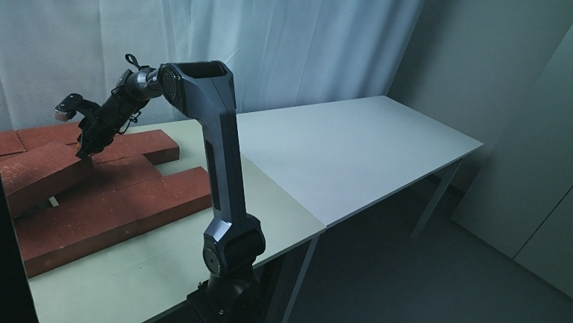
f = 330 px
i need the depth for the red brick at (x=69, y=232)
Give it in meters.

0.642

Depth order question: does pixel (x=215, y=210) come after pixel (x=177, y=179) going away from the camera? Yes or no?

No

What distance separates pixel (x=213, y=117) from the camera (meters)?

0.474

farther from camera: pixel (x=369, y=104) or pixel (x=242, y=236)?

pixel (x=369, y=104)

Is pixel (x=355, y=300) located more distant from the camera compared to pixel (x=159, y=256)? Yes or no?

Yes

